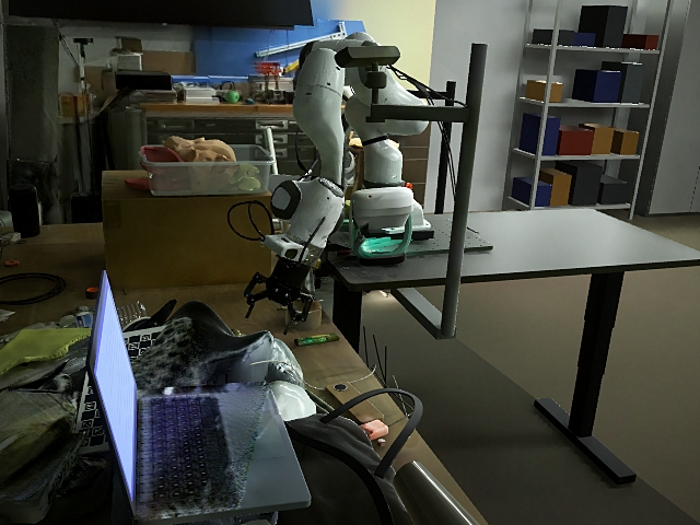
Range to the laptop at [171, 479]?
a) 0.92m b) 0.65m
a
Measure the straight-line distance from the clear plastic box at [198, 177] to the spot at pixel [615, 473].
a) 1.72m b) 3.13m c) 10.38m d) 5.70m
a
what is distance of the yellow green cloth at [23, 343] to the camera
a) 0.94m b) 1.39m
b
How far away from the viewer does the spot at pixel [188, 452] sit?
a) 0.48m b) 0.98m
b
